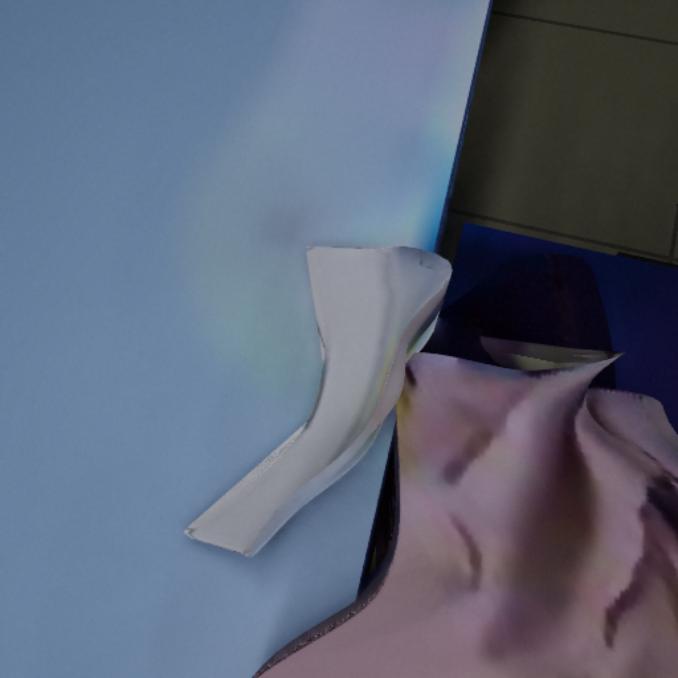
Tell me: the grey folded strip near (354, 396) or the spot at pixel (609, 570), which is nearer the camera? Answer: spot at pixel (609, 570)
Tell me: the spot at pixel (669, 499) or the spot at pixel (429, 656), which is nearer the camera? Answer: spot at pixel (429, 656)
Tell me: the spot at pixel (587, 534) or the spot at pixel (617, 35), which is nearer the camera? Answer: spot at pixel (587, 534)
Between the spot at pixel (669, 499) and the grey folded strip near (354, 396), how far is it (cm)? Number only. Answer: 22.4
